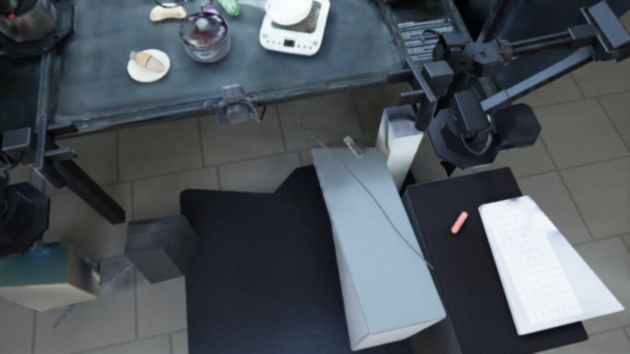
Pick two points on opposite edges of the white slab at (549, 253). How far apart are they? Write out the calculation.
True size ≈ 31.5 cm
Opposite edges: (532, 199), (571, 322)
Size in the image = √((571 - 532)² + (322 - 199)²) = 129 px
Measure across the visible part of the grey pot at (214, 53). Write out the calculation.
True size ≈ 10.5 cm
Opposite edges: (187, 52), (230, 44)
Size in the image = √((230 - 187)² + (52 - 44)²) = 44 px
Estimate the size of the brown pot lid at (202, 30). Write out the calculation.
True size ≈ 11.4 cm
Opposite edges: (179, 30), (228, 30)
Size in the image = 228 - 179 = 49 px
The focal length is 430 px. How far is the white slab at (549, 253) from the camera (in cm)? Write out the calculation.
Depth = focal length · true size / size in the image = 430 · 31.5 / 129 = 105.0 cm
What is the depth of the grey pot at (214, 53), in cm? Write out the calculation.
Depth = focal length · true size / size in the image = 430 · 10.5 / 44 = 102.6 cm
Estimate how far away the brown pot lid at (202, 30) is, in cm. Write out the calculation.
Depth = focal length · true size / size in the image = 430 · 11.4 / 49 = 100.0 cm
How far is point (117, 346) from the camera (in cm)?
147.8
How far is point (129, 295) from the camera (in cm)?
155.4
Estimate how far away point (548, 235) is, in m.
1.120
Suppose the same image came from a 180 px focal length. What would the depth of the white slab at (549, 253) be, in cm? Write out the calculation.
Depth = focal length · true size / size in the image = 180 · 31.5 / 129 = 44.0 cm
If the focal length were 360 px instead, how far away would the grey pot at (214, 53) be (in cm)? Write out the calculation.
Depth = focal length · true size / size in the image = 360 · 10.5 / 44 = 85.9 cm
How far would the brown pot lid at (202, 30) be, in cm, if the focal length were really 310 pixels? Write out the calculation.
Depth = focal length · true size / size in the image = 310 · 11.4 / 49 = 72.1 cm
